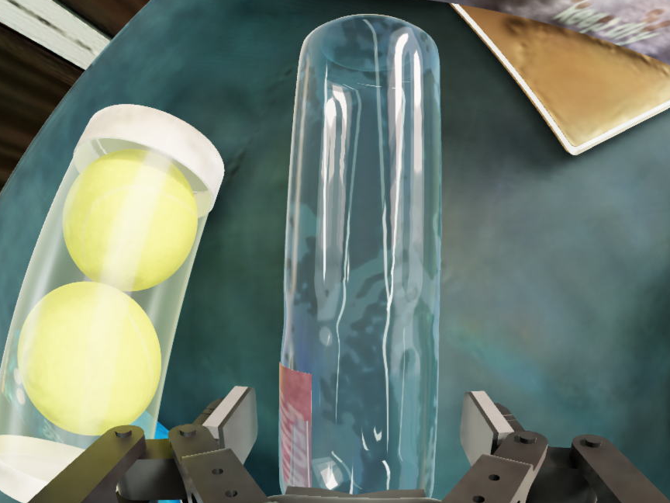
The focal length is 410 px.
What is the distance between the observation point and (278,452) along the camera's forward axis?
0.184m

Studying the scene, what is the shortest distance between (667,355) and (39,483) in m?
0.250

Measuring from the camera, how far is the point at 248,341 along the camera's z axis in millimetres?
194

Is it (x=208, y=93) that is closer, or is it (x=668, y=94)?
(x=668, y=94)

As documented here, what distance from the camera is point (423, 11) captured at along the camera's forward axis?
0.611 feet

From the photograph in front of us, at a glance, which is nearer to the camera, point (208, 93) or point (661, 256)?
point (661, 256)

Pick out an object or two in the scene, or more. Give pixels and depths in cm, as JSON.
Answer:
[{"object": "brown notebook", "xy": [575, 103], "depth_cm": 15.1}, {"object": "clear plastic bottle", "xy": [361, 150], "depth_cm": 12.6}]

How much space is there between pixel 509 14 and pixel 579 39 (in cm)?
3.6

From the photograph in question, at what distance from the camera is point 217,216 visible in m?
0.206

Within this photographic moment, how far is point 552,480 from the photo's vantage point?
0.087 metres

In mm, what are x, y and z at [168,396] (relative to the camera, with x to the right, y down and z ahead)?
(-93, 78, 206)

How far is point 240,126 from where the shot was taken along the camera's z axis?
208 mm

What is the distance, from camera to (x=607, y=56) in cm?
14.8

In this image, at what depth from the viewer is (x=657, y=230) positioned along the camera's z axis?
0.144 metres

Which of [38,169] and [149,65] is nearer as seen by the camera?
[149,65]

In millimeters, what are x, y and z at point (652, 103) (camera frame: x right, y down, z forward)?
(143, -71, 140)

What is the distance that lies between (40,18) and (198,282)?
443 mm
